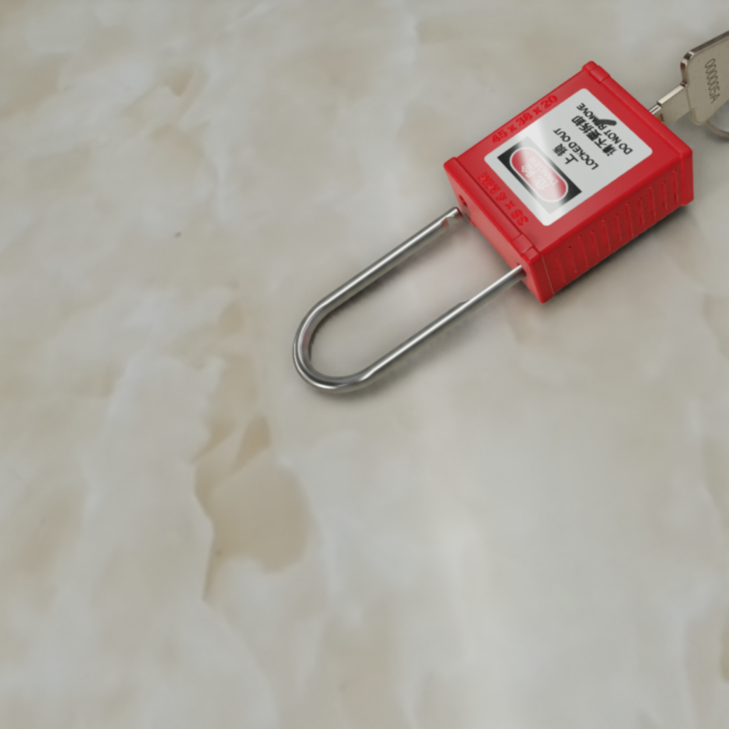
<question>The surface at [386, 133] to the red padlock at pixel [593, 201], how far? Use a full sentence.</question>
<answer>Measured in 3D, the distance from the surface at [386, 133] to the red padlock at pixel [593, 201] is 77 mm.</answer>
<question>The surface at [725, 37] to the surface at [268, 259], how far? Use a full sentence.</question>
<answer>Measured in 3D, the distance from the surface at [725, 37] to the surface at [268, 259] is 126 mm.</answer>
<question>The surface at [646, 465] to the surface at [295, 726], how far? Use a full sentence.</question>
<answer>Measured in 3D, the distance from the surface at [646, 465] to the surface at [295, 726] is 93 mm.</answer>
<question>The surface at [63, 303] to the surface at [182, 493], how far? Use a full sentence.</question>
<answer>Measured in 3D, the distance from the surface at [63, 303] to the surface at [182, 493] is 74 mm.</answer>
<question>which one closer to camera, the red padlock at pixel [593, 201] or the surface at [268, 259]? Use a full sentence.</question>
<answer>Comparing the red padlock at pixel [593, 201] with the surface at [268, 259], the nearer to the camera is the red padlock at pixel [593, 201].</answer>
